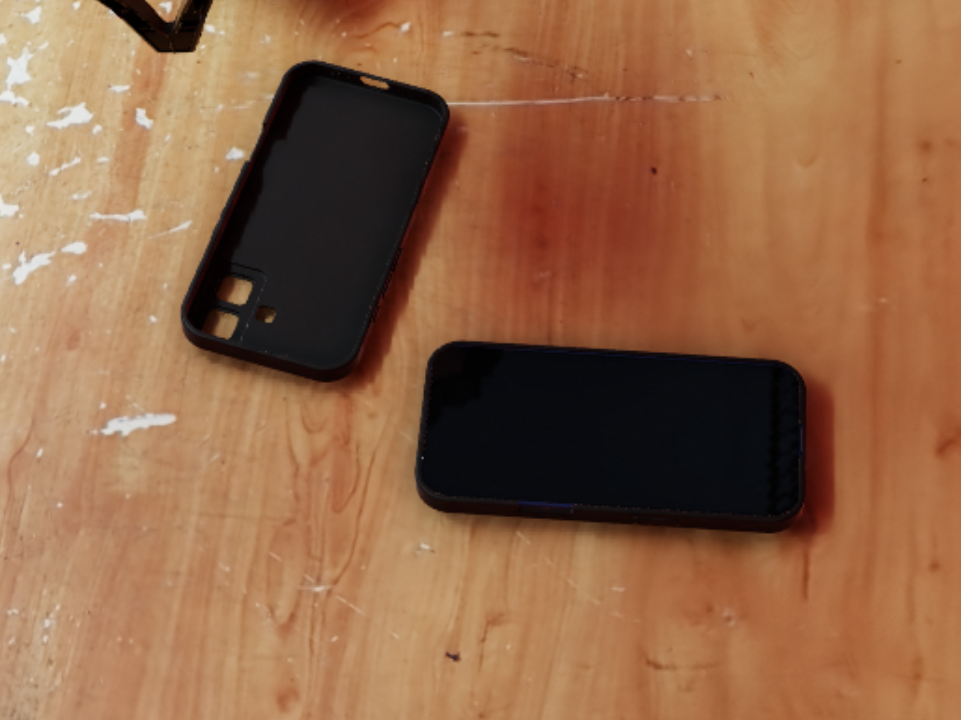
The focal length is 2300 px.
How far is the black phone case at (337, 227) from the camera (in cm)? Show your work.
Real size ≈ 7.7 cm
Edge pixels: (233, 187), (402, 253)
Apparent size = √((402 − 233)² + (253 − 187)²) = 181 px
Distance = focal length × real size ÷ apparent size = 2300 × 7.7 ÷ 181 = 97.8 cm
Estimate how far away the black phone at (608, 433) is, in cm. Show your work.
Real size ≈ 14.6 cm
Edge pixels: (427, 422), (802, 445)
Apparent size = √((802 − 427)² + (445 − 422)²) = 376 px
Distance = focal length × real size ÷ apparent size = 2300 × 14.6 ÷ 376 = 89.3 cm
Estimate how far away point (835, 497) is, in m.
0.893
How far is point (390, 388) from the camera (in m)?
0.917
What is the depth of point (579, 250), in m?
0.956
